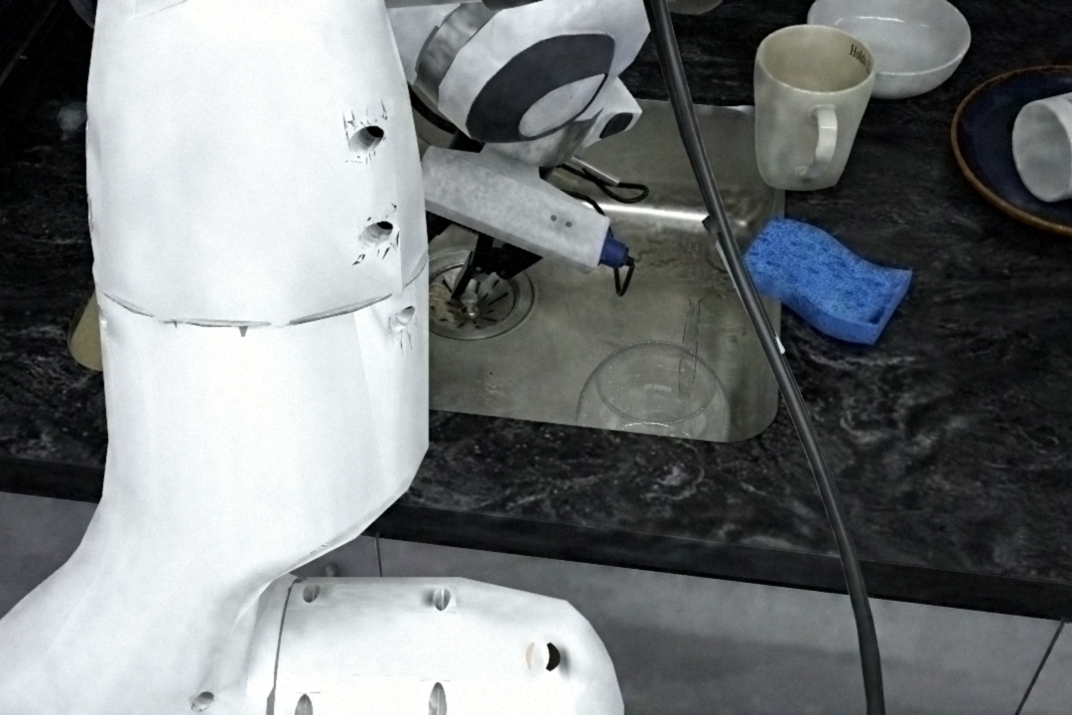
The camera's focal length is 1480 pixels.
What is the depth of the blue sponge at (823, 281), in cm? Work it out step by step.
Real size ≈ 11.9 cm
Edge pixels: (749, 247), (892, 313)
Size in the image = √((892 - 749)² + (313 - 247)²) = 157 px
Depth = focal length × real size / size in the image = 1480 × 11.9 / 157 = 112.2 cm
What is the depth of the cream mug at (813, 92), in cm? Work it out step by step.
Real size ≈ 13.2 cm
Edge pixels: (806, 190), (819, 24)
Size in the image = √((819 - 806)² + (190 - 24)²) = 167 px
Depth = focal length × real size / size in the image = 1480 × 13.2 / 167 = 117.0 cm
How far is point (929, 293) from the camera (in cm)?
113.2
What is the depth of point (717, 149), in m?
1.34
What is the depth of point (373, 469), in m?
0.49
